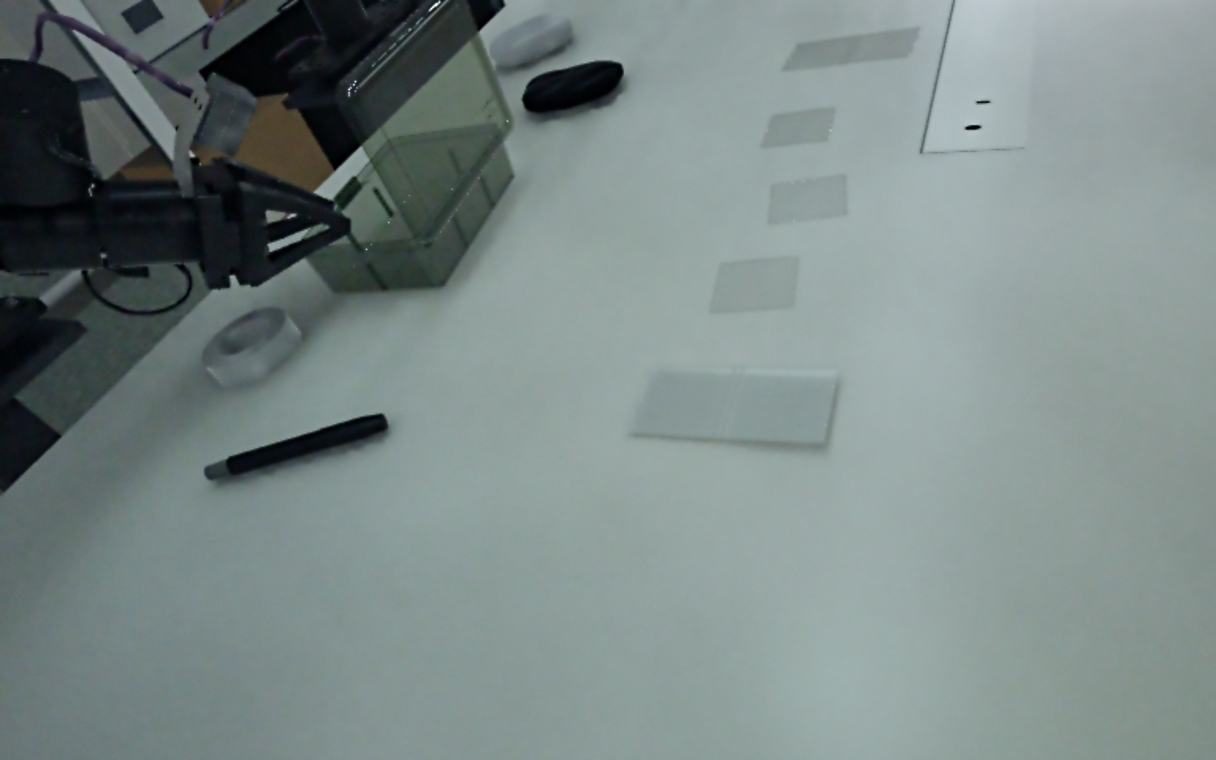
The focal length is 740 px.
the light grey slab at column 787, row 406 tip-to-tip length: 106 millimeters
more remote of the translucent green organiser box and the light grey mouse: the light grey mouse
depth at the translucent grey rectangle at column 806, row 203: 502 millimeters
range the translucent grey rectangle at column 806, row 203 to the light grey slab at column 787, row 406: 186 millimeters
